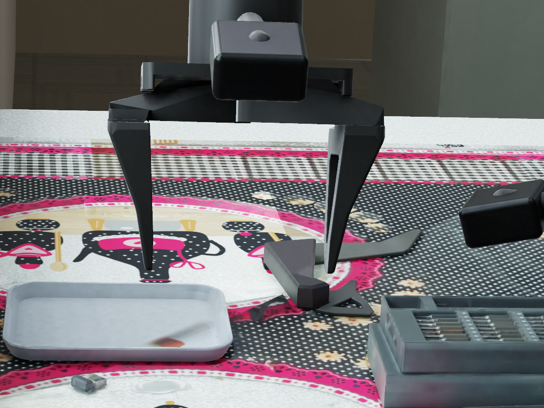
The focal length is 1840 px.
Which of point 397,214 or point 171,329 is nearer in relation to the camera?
point 171,329

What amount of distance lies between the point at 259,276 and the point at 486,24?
127.0cm

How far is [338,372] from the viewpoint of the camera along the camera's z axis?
1.19 metres

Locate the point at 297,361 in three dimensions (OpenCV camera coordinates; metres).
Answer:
(0.017, 0.103, 1.204)

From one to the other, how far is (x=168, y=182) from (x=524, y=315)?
47.3 centimetres

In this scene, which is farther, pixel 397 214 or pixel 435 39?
pixel 435 39

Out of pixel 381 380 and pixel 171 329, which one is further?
pixel 171 329

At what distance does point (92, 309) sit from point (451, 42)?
53.98 inches

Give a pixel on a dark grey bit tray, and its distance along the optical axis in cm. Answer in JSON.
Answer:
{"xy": [518, 328], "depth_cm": 115.3}

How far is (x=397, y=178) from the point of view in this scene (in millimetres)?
1620

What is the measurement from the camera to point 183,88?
3.076ft

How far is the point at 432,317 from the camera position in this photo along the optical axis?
117.0 cm

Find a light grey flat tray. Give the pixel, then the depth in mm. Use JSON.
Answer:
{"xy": [29, 309], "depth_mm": 1263}

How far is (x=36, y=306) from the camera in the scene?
4.165 feet

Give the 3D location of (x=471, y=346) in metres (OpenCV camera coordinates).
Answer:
(0.123, 0.087, 1.126)

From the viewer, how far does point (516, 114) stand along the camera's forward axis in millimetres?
2597

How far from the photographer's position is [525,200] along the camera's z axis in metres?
0.95

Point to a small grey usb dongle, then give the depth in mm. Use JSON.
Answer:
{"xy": [91, 380], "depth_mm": 1137}

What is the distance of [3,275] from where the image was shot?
133.3 centimetres

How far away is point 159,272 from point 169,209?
6.07 inches
